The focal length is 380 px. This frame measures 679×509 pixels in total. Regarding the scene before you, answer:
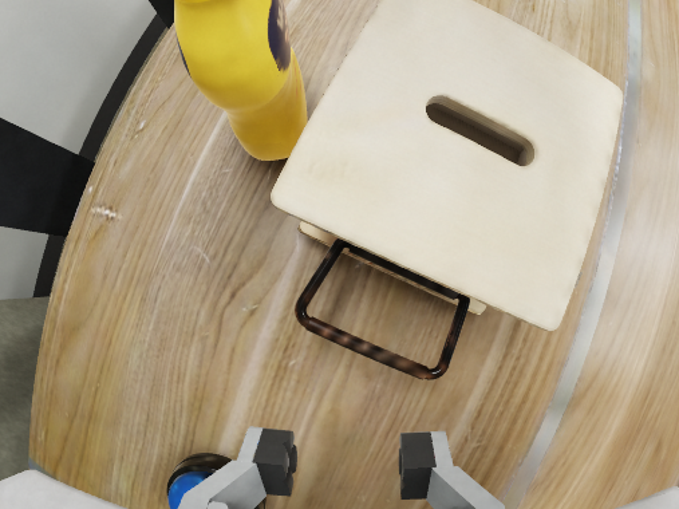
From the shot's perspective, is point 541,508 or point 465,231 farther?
point 541,508

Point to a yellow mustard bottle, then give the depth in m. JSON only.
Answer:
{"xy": [218, 39], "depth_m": 0.143}

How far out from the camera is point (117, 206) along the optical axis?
0.295 meters

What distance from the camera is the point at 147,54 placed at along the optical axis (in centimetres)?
121.1

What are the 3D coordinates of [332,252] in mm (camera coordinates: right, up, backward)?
(-4, 1, -216)

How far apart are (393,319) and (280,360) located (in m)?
0.093

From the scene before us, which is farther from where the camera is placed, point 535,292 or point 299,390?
point 299,390

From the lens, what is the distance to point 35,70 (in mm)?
752

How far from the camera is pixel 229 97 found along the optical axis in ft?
0.572

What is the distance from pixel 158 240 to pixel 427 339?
0.767 ft

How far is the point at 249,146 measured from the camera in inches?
9.98

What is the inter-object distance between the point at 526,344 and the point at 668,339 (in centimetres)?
18.0

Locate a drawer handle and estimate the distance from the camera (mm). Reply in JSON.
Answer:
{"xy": [362, 348], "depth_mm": 214}

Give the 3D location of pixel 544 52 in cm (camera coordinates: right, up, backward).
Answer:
(11.0, 11.0, -16.2)

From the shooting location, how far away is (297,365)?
28.4 cm

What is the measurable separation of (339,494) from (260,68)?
31.8cm

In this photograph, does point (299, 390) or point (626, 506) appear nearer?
point (626, 506)

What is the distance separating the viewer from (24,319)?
92.4 centimetres

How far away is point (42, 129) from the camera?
88.6 cm

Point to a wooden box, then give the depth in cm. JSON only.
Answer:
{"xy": [535, 225], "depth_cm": 15.9}
